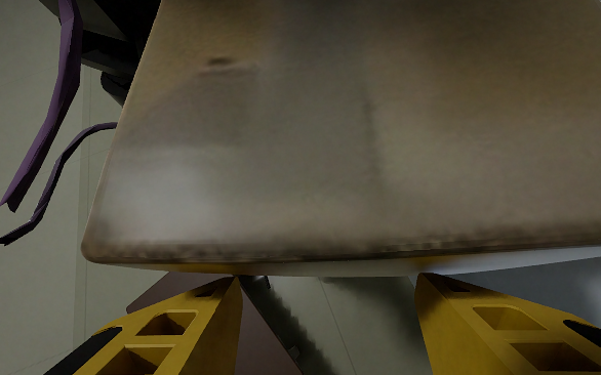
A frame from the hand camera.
<question>What's the distance to the surface at x=585, y=367 from the camera position? (in centimetres)</question>
<answer>4.9 cm.</answer>
<question>So how far is the surface at x=290, y=342 from the surface at x=497, y=36? (in centimetres)</question>
<answer>90.3 cm.</answer>
<question>Depth estimate for the surface at x=478, y=293, please. (in centimetres)</question>
<answer>7.1 cm.</answer>
<question>camera to the surface at x=175, y=102 distance pls
(in centimetres)</question>
<answer>6.8 cm.</answer>
<question>Let me know the depth of the surface at x=328, y=319. (in centimetres)</question>
<answer>82.4 cm.</answer>
